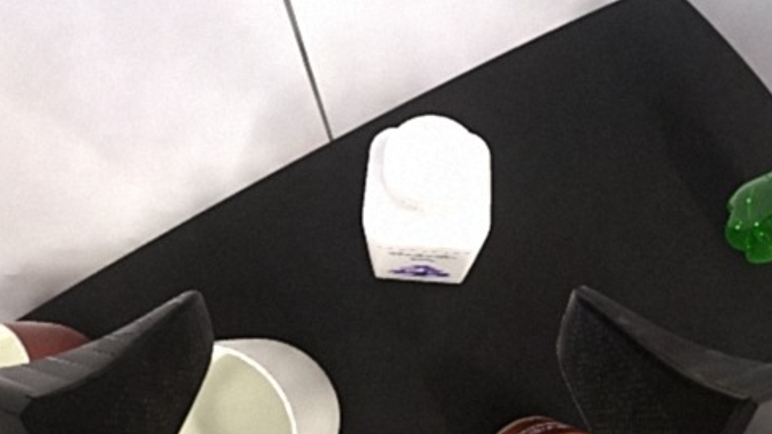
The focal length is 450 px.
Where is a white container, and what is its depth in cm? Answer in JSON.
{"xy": [444, 190], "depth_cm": 16.6}
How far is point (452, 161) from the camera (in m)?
0.170
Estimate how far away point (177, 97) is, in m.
0.209
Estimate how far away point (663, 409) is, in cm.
6.2
